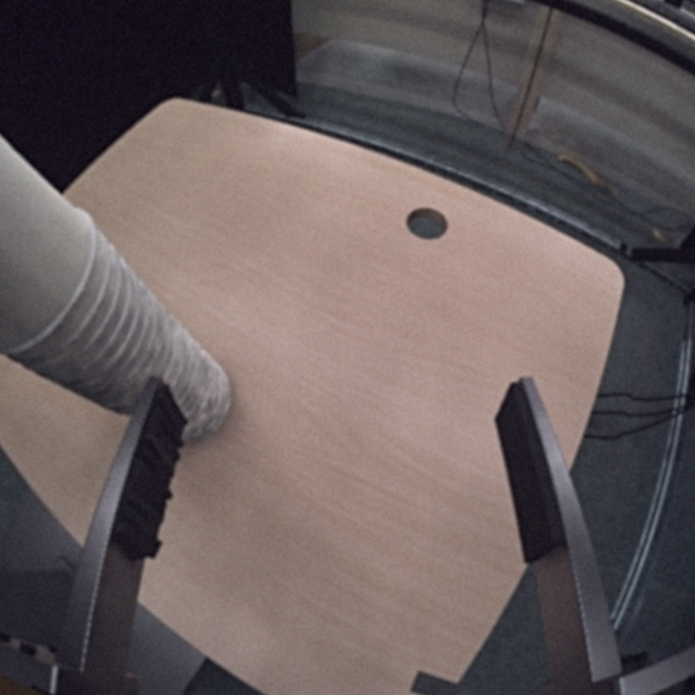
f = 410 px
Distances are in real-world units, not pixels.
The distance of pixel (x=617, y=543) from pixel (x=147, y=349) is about 129cm.
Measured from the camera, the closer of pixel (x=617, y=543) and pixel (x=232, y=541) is pixel (x=232, y=541).
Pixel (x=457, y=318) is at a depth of 41cm.
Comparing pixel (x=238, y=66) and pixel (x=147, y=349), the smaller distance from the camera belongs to pixel (x=147, y=349).
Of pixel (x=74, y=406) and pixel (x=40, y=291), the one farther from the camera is pixel (x=74, y=406).
